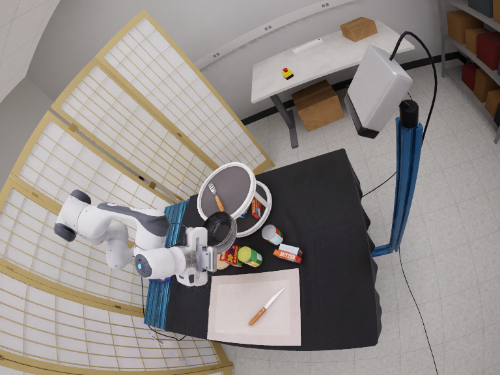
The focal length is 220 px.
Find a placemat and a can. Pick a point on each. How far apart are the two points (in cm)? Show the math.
Placemat: pixel (236, 300), depth ≈ 87.3 cm
Can: pixel (271, 232), depth ≈ 87.3 cm
Offset across the image ≈ 33.7 cm
Depth offset = 87.3 - 87.3 = 0.0 cm
Straight-line distance = √(offset across the image² + depth offset²) = √(33.7² + 0.0²) = 33.7 cm
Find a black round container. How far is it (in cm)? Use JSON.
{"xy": [222, 222], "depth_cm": 84.6}
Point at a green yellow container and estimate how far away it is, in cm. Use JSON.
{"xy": [249, 257], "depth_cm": 84.4}
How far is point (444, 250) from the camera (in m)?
1.050
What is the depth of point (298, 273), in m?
0.804
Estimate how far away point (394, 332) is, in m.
0.992
